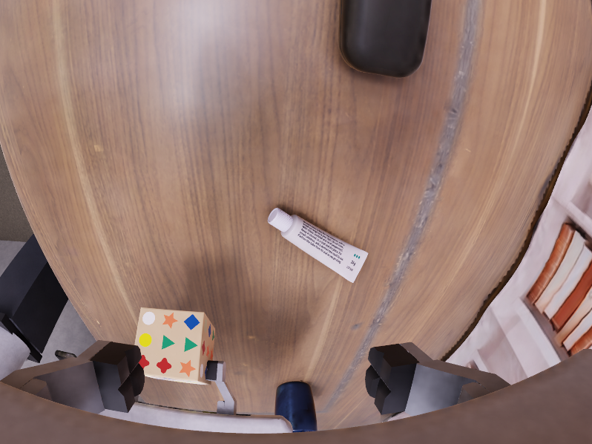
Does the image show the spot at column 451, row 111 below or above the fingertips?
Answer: above
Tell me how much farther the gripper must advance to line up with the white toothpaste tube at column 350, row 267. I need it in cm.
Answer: ~21cm
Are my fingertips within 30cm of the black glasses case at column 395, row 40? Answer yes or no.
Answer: yes
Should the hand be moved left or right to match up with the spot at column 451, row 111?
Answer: right
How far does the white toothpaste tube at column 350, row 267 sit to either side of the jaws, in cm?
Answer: 10cm right
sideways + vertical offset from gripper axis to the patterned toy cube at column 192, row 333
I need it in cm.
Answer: 5cm left; 4cm down
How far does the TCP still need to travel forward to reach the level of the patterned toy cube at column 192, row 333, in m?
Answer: ~0.12m
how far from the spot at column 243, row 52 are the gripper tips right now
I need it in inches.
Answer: ~8in
